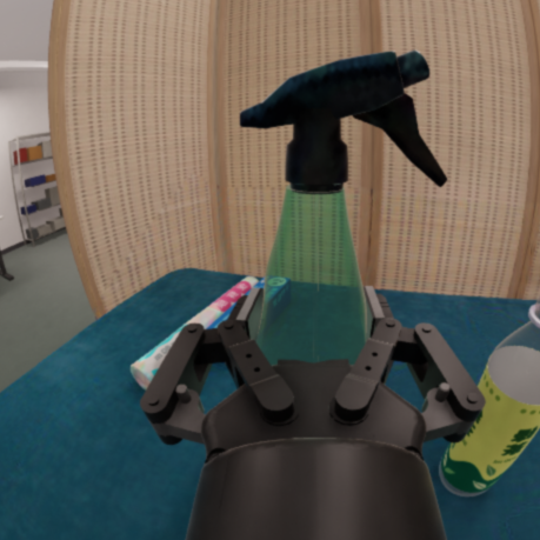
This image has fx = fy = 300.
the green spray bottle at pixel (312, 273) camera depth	14 cm
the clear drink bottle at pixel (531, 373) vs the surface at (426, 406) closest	the surface at (426, 406)
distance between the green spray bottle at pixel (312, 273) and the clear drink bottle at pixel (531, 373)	15 cm
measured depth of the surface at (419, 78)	10 cm
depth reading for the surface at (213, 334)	15 cm
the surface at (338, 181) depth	13 cm
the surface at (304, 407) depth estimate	10 cm
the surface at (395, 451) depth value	6 cm
